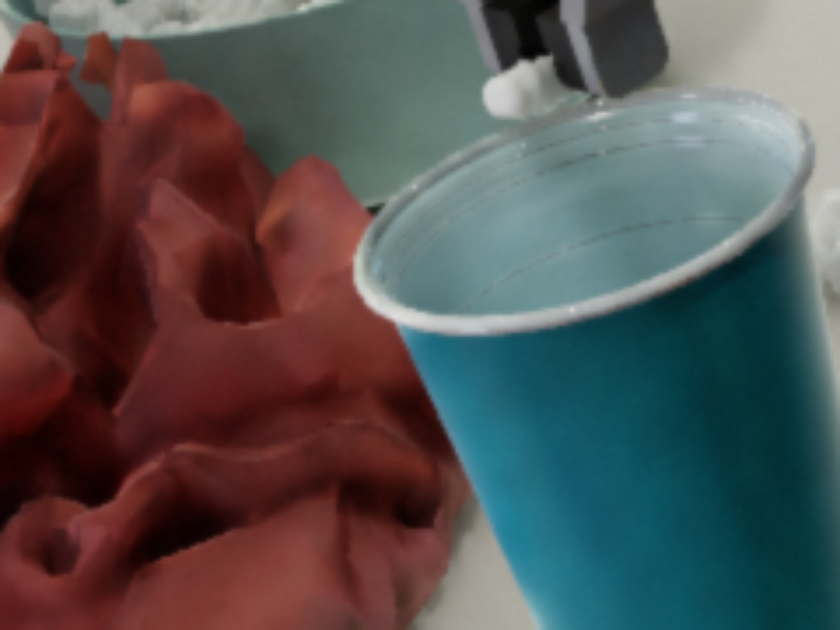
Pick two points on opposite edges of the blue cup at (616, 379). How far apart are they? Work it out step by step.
Actual span ≈ 7.8 cm
Edge pixels: (434, 406), (832, 349)
Apparent span = √((832 - 434)² + (406 - 349)²) = 402 px
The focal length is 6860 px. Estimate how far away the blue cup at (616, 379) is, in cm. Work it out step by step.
Depth = focal length · actual span / apparent span = 6860 · 7.8 / 402 = 133.1 cm
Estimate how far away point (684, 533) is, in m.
1.324
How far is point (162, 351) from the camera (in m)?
1.452
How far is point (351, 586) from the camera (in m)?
1.430
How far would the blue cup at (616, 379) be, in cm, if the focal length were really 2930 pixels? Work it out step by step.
Depth = focal length · actual span / apparent span = 2930 · 7.8 / 402 = 56.9 cm
